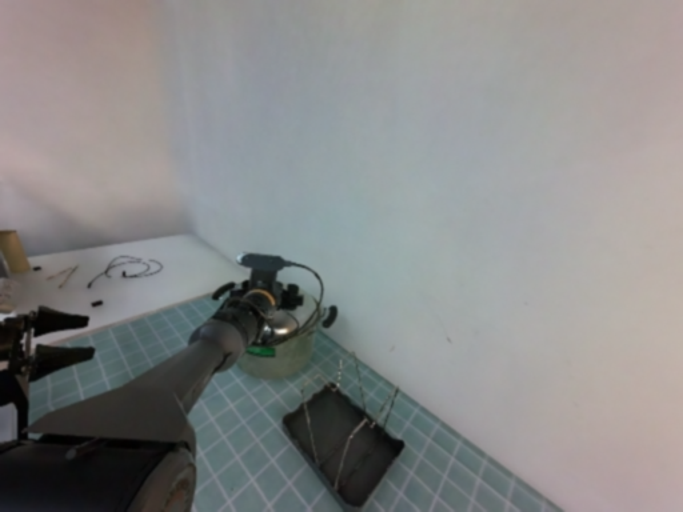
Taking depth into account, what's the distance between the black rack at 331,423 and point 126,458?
46.5 cm.
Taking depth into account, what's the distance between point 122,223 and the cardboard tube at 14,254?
35.3 cm.
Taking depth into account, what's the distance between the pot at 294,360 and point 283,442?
15.5 cm.
